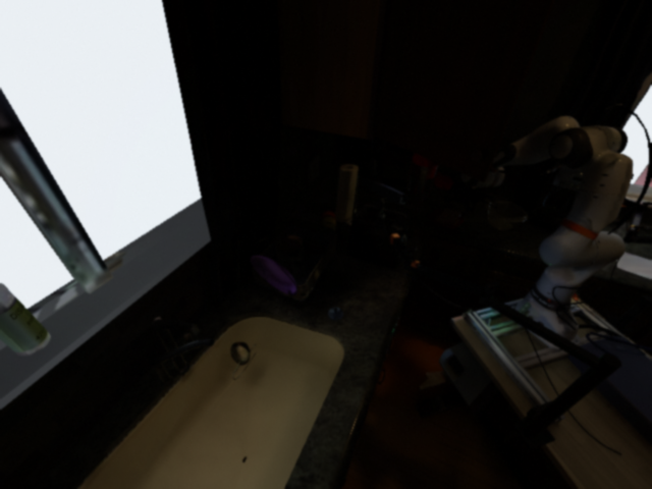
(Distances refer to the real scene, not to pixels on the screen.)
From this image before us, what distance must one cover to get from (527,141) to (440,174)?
896mm

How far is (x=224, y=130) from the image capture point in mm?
837

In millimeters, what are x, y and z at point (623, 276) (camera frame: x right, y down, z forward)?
(1250, 135, 1270)

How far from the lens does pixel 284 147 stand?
1272mm

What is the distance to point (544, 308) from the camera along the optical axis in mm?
1089

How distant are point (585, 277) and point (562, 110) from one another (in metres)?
1.02

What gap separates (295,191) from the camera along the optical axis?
4.844 ft

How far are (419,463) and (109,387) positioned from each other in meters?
1.45

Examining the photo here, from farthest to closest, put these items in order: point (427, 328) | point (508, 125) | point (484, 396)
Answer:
point (427, 328)
point (508, 125)
point (484, 396)

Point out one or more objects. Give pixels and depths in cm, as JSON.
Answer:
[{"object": "paper towel roll", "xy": [341, 210], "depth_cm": 148.5}, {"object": "clear container", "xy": [506, 216], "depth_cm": 157.9}]

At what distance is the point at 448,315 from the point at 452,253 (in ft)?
1.49

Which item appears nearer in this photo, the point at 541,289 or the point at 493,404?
the point at 541,289

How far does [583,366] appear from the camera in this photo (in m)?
1.03

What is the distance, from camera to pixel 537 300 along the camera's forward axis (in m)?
1.10

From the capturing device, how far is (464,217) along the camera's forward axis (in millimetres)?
1599

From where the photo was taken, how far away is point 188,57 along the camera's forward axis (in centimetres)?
67.2

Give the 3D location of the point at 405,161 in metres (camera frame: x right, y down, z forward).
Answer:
(0.536, -0.556, 2.030)

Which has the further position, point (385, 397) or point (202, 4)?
point (385, 397)
